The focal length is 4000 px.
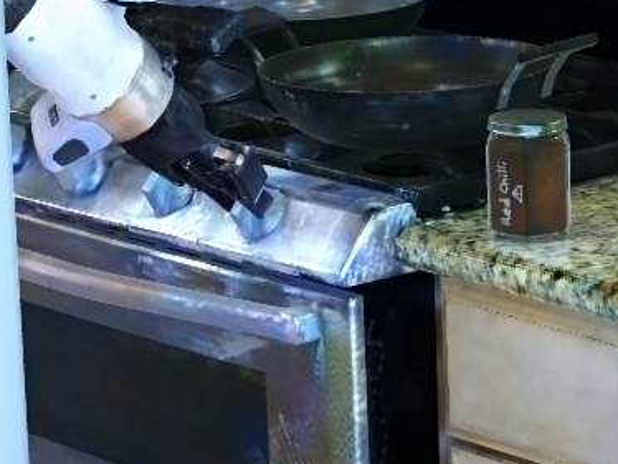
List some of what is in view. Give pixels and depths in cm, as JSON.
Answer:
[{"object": "dark grey pan", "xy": [451, 109], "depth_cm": 343.1}]

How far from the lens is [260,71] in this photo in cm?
355.2

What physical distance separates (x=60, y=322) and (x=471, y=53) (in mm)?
453

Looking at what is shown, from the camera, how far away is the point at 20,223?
146.16 inches

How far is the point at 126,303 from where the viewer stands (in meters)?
3.512

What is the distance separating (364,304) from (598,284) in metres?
0.260

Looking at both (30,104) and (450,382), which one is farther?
(30,104)

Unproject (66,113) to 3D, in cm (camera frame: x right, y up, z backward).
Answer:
(-19.9, 9.8, -329.7)

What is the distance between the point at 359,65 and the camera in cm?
366.4

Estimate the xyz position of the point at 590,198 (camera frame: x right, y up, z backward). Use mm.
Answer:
(244, 29, -3460)

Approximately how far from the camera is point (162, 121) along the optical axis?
3.299m

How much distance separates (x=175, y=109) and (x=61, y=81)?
12.4 centimetres

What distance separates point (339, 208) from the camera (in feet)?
11.148

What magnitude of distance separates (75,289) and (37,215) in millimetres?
162

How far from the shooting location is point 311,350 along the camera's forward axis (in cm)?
341.6

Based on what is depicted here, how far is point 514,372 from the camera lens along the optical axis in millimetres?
3317

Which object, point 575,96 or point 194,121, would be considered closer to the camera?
point 194,121

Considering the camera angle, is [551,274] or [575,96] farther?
[575,96]
